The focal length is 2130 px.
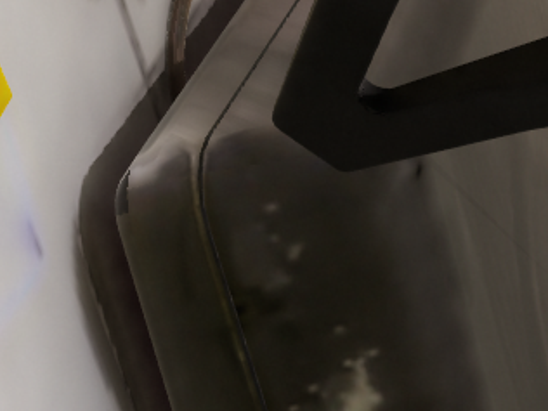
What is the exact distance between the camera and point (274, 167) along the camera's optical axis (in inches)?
25.13

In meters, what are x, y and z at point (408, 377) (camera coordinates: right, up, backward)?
(0.041, -0.052, -0.651)

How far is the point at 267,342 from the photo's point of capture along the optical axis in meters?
0.659

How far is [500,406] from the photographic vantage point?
0.679m

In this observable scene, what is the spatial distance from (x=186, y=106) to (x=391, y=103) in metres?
0.393

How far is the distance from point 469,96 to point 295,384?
1.236ft

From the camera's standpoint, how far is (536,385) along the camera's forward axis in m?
0.734

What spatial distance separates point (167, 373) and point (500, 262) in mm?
117

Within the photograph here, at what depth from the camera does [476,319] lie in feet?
2.182

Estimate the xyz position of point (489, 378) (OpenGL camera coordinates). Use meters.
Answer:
(0.067, -0.054, -0.672)

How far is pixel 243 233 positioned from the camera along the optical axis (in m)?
0.644

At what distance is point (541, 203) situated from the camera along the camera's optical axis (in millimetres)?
786

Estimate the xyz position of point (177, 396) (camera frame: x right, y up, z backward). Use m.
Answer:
(-0.031, -0.061, -0.682)

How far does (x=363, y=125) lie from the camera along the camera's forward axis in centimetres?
30.4

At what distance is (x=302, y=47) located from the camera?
29.6 centimetres

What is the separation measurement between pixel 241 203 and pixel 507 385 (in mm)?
114
